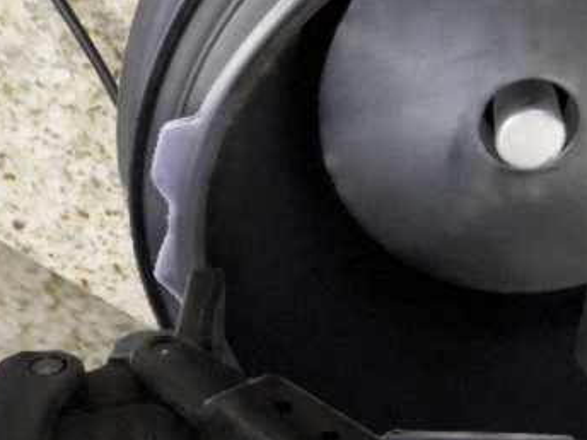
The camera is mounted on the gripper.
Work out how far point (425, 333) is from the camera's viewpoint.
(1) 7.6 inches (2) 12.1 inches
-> 2
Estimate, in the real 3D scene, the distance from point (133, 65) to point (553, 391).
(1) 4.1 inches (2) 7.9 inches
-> 2
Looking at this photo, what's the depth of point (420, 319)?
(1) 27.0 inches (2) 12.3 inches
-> 2
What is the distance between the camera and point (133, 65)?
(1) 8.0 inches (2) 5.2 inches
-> 1
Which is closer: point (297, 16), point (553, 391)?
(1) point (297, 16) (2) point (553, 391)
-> 1
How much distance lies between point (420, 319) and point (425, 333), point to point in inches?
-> 0.3 inches
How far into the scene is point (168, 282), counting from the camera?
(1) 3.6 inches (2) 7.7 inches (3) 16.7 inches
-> 2
